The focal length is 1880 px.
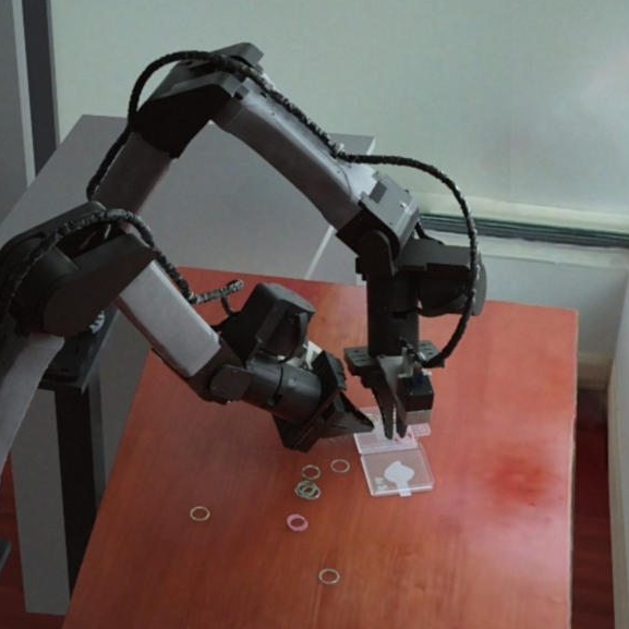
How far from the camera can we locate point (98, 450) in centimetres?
237.2

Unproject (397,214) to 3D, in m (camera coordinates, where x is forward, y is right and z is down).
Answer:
(1.974, 0.087, -0.105)

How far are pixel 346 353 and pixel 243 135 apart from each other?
10.91 inches

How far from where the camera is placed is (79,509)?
7.911ft

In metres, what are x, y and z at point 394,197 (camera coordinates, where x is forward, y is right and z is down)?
(1.986, 0.084, -0.123)

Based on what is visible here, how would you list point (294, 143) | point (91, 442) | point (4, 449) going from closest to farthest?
1. point (4, 449)
2. point (294, 143)
3. point (91, 442)

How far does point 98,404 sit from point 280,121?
1.817 feet

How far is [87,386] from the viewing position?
227.6 cm

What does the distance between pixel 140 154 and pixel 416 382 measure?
1.268 ft

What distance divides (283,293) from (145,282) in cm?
22.8

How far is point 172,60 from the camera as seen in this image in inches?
76.22

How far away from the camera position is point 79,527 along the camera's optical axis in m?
2.43

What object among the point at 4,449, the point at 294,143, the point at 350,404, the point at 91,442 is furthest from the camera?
the point at 91,442

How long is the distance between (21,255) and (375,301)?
440 mm

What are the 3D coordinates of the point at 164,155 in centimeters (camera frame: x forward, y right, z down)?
(200.8, -16.1, -17.0)

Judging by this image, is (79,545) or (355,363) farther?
(79,545)

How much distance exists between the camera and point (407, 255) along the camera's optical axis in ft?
6.57

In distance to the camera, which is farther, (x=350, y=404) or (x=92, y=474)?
(x=92, y=474)

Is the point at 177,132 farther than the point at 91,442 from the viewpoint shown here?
No

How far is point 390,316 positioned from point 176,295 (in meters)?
0.28

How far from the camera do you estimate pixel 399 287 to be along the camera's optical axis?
2.01 meters

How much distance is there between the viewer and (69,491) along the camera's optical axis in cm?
239.4

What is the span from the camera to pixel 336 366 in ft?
6.72
